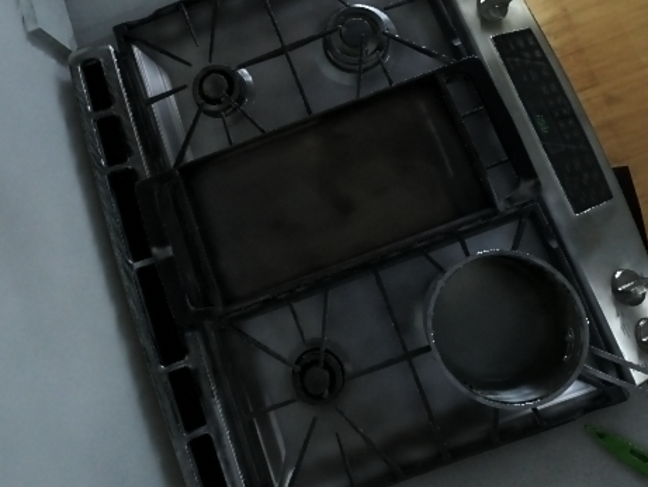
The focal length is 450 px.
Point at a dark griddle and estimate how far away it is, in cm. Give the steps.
Pixel: (288, 214)
Edges: (153, 258), (515, 123)
Apparent size = √((515 − 153)² + (258 − 123)²) = 386 px
True size ≈ 52.7 cm
Depth = focal length × true size ÷ apparent size = 450 × 52.7 ÷ 386 = 61.4 cm
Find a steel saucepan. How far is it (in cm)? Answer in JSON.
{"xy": [484, 306], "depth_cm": 60.2}
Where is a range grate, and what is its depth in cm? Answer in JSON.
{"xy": [259, 458], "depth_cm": 60.8}
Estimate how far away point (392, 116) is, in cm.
64.5
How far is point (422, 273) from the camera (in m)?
0.69
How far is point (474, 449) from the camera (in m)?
0.59
